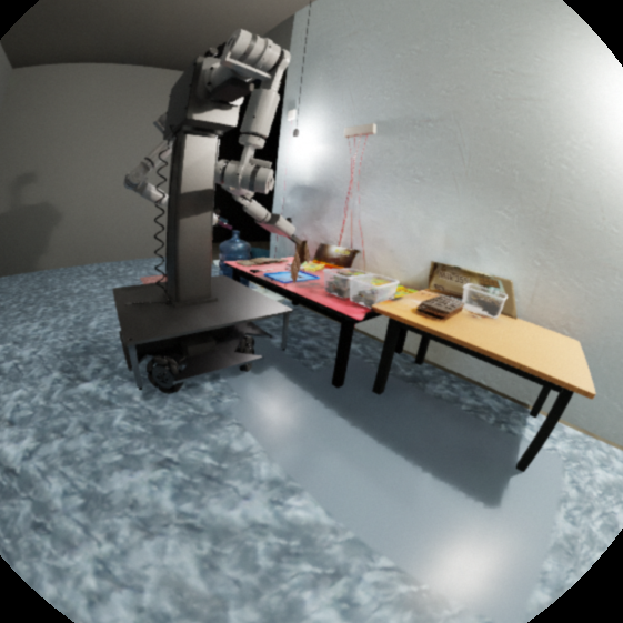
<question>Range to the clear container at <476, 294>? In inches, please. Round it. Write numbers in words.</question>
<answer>thirty-six inches</answer>
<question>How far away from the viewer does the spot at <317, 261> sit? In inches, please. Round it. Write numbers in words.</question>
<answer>sixty-five inches</answer>
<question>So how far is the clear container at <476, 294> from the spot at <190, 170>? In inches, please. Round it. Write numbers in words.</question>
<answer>forty-four inches</answer>
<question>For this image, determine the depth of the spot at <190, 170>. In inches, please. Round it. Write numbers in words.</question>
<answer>twenty-nine inches</answer>
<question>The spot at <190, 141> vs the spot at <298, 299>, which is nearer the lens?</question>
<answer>the spot at <190, 141></answer>
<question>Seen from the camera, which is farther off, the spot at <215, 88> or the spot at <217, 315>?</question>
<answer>the spot at <217, 315></answer>
